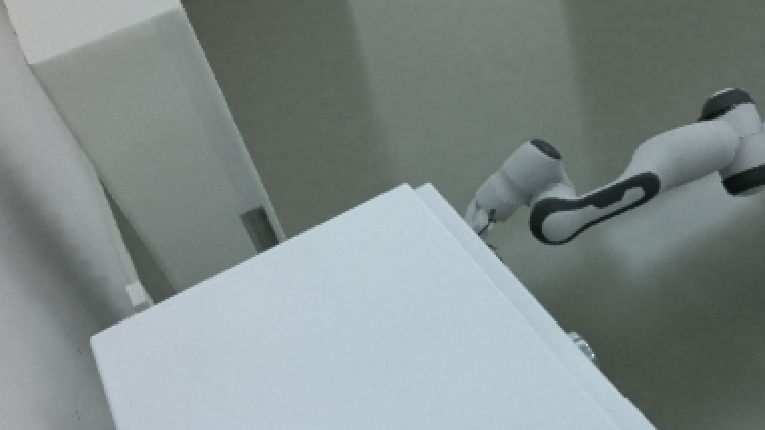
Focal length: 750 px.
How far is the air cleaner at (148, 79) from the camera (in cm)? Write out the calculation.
True size ≈ 19.5 cm
Endpoints: (64, 120), (202, 53)
Size in pixels = √((202 − 64)² + (120 − 53)²) = 153 px
Depth = focal length × true size ÷ size in pixels = 750 × 19.5 ÷ 153 = 95.6 cm
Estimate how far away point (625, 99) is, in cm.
239.3
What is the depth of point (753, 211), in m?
2.005
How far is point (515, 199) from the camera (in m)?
1.535
